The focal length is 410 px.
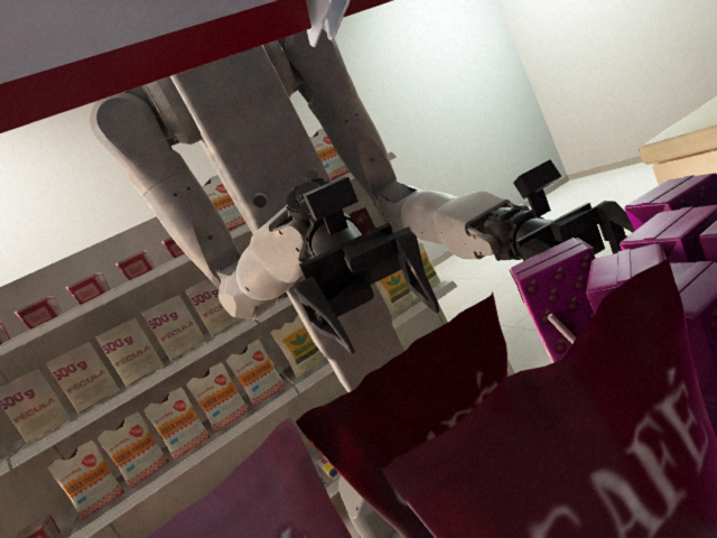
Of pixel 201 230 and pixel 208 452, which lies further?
pixel 208 452

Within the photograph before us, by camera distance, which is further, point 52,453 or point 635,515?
point 52,453

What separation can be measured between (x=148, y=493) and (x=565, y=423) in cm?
176.1

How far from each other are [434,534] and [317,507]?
6.7 centimetres

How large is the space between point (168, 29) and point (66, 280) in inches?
71.56

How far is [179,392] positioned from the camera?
1614 millimetres

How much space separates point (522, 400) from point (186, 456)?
174.1cm

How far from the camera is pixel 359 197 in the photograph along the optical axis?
83.86 inches

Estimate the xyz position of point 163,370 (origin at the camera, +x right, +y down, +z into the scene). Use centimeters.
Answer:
(-72.2, 37.5, 151.5)

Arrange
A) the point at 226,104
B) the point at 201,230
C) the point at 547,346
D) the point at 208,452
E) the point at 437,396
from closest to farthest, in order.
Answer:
the point at 437,396 → the point at 547,346 → the point at 226,104 → the point at 201,230 → the point at 208,452

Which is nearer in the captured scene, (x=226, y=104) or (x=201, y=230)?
(x=226, y=104)

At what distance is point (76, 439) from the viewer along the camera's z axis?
1.656m

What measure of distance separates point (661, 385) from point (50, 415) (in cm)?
181.4

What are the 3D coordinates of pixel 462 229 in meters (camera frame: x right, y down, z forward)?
(0.167, -0.064, 0.659)

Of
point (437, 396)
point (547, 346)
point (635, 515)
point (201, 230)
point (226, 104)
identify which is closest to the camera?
point (635, 515)

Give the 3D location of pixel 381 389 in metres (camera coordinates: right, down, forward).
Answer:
(0.011, 0.057, 0.193)

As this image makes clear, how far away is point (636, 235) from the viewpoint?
264mm

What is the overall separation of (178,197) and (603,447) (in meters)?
0.869

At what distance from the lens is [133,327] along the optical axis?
153.3 cm

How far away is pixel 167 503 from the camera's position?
5.830 feet

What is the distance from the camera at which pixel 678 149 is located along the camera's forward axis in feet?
3.118

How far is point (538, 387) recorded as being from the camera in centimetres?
12.6

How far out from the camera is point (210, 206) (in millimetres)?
884
